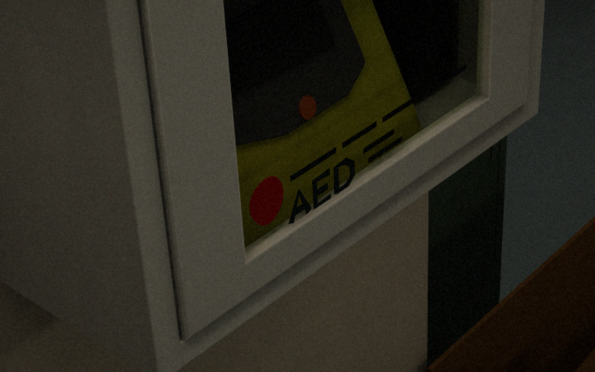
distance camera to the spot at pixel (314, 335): 1.34m
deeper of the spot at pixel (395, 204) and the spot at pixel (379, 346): The spot at pixel (379, 346)
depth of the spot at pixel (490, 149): 1.86m
